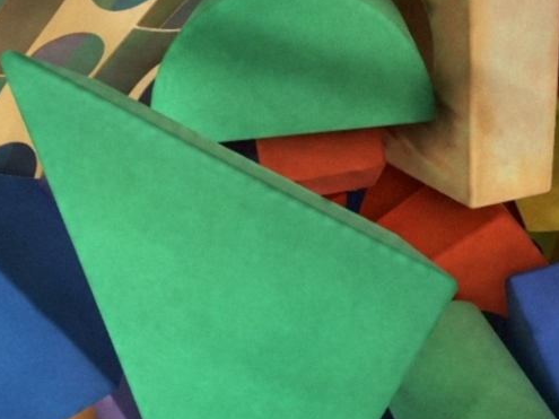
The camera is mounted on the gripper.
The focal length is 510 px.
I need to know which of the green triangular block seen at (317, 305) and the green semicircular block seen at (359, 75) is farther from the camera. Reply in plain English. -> The green semicircular block.
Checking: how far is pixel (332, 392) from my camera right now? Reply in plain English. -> Somewhere near 77mm.
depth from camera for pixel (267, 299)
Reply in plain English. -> I'd estimate 75mm.
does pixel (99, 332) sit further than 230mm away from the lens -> no
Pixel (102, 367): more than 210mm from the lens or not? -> no
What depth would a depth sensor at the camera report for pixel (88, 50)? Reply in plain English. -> About 154mm from the camera.
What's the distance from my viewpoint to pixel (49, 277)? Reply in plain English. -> Somewhere near 130mm.
